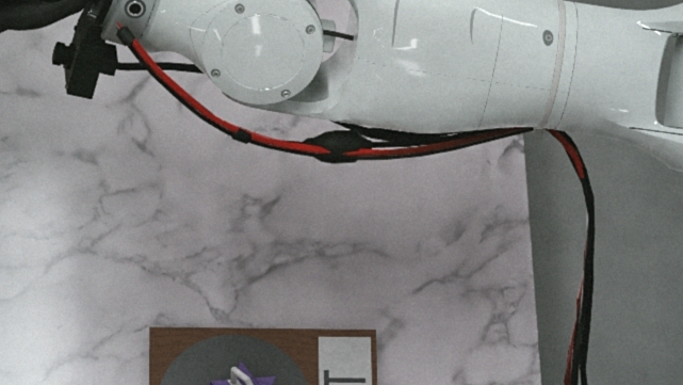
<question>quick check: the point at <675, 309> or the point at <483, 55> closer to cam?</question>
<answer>The point at <483, 55></answer>
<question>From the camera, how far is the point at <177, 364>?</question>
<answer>2.39 m</answer>
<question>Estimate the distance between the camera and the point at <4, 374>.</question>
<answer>2.38 m</answer>
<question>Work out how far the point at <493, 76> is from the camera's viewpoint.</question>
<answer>2.19 m</answer>
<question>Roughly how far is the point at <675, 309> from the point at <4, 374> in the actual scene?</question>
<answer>1.02 m</answer>
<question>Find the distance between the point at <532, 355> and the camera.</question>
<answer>2.42 m</answer>
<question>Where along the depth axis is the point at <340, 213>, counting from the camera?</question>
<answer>2.45 m</answer>
